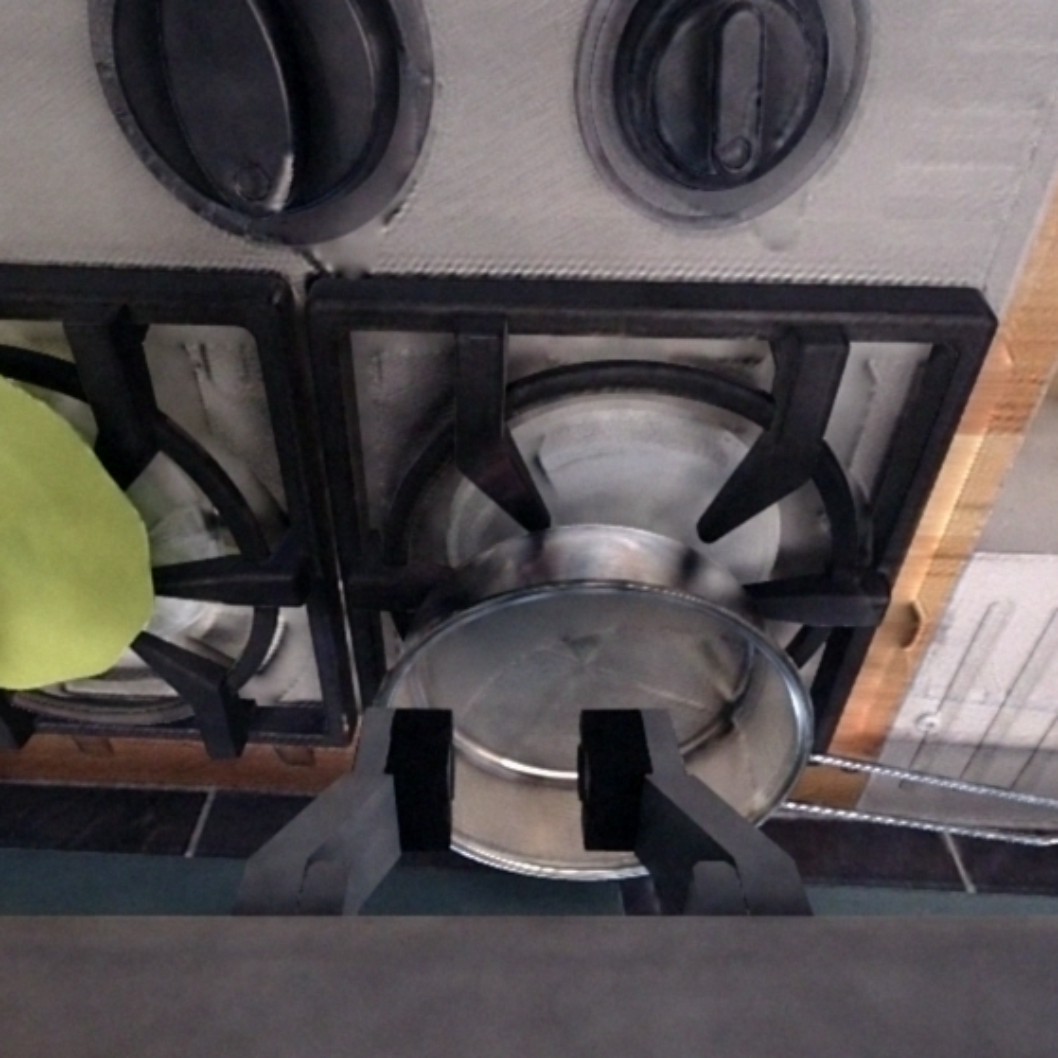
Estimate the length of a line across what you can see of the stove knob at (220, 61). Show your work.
True size ~ 4.6 cm
Opposite edges: (123, 94), (385, 6)
Apparent size = sqrt((385 - 123)**2 + (94 - 6)**2) = 276 px
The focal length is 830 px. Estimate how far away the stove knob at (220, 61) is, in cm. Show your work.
Distance from the camera = focal length * true size / apparent size = 830 * 4.6 / 276 = 13.8 cm
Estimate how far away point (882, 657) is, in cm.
24.5
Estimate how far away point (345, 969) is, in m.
0.088
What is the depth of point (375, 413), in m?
0.189
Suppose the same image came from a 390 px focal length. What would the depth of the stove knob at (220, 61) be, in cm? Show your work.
Distance from the camera = focal length * true size / apparent size = 390 * 4.6 / 276 = 6.5 cm
